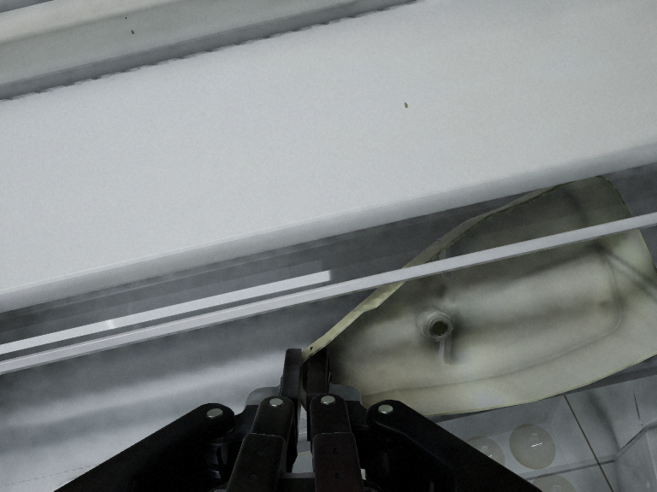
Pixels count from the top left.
In this image, the depth of the surface at (555,370) is roughly 20.2 cm.
Seen from the camera, the surface at (592,40) lies at a depth of 16.3 cm.
The surface at (164,76) sits 17.5 cm from the camera.
As for the surface at (434,471) and the surface at (634,264), the farther away is the surface at (634,264).
From the surface at (164,76) to the surface at (101,423) it is 16.5 cm.
Looking through the camera, the surface at (101,423) is about 23.5 cm away.
The surface at (191,366) appears at a camera distance of 24.5 cm.
